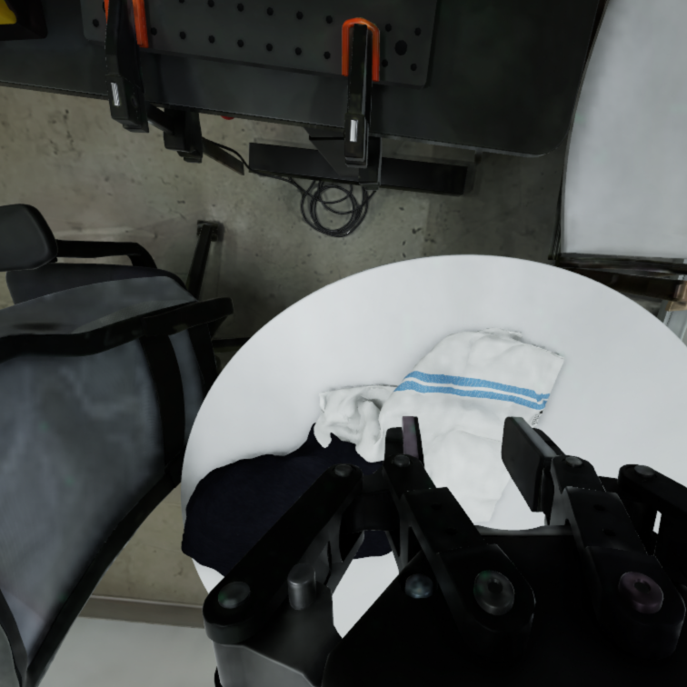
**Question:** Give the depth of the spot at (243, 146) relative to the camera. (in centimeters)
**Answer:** I'd say 118.7 cm.

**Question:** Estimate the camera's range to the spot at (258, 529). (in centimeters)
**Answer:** Estimated at 53.8 cm.

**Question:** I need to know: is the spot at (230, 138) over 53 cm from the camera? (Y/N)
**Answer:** Y

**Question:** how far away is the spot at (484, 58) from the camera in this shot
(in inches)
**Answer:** Close to 13.9 in.

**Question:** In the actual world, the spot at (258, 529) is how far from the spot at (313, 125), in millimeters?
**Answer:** Around 503 mm.

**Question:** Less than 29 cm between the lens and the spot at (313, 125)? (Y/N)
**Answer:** N

